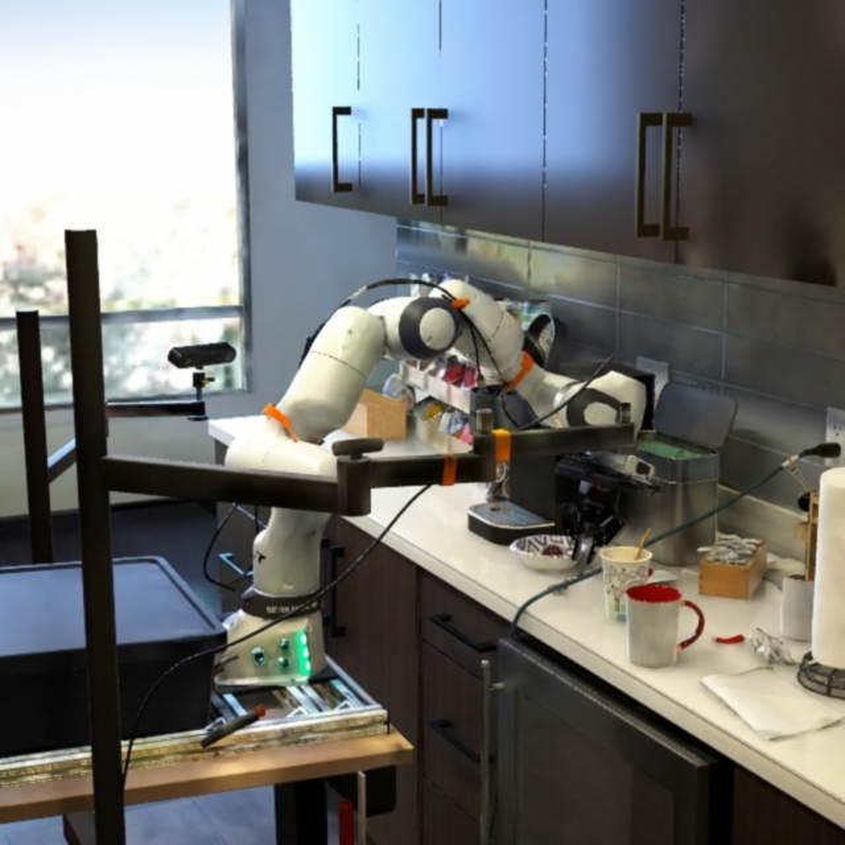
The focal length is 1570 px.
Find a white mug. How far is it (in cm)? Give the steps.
Position in the image: (664, 606)
Opposite edges: (663, 586), (667, 666)
Span in pixels = √((667 - 663)² + (666 - 586)²) = 80 px
Actual span ≈ 13.0 cm
Distance from the camera = focal length · actual span / span in pixels = 1570 · 13.0 / 80 = 255.1 cm
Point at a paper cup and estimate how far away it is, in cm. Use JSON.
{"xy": [621, 577], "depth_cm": 266.1}
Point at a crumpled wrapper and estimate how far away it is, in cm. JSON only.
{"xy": [757, 643], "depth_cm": 252.7}
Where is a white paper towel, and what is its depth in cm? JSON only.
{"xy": [767, 696], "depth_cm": 233.9}
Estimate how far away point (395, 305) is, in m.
2.63
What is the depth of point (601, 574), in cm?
296.0
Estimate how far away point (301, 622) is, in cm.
256.8
